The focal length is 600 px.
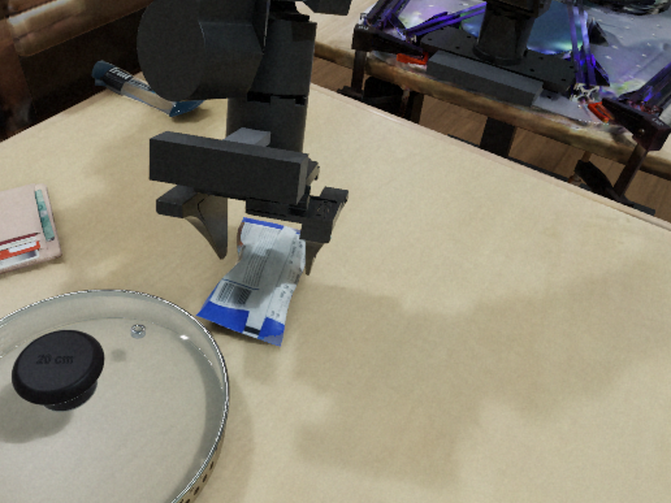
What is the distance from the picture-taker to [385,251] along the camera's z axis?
0.572 meters

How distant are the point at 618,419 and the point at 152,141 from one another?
0.392 metres

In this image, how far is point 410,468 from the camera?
41.9 cm

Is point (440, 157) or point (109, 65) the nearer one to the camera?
point (440, 157)

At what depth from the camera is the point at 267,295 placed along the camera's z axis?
0.500 metres

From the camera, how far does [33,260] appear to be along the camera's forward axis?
0.523 metres

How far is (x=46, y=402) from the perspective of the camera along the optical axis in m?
0.349

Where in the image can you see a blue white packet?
(277, 265)

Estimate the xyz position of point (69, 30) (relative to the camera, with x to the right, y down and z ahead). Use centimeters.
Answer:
(-82.4, -68.5, 182.7)

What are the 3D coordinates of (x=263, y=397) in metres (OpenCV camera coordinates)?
(-0.055, 0.110, 0.451)

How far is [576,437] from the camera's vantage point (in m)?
0.445

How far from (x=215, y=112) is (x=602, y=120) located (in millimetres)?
467

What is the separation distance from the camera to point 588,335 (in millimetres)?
515

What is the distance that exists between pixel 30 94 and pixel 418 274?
5.669 ft

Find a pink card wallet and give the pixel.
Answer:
(29,224)

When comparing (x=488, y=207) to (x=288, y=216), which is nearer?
(x=288, y=216)

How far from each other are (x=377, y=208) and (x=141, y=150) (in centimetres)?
27.3

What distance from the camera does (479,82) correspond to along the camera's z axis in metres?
0.742

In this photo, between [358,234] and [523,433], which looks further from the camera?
[358,234]
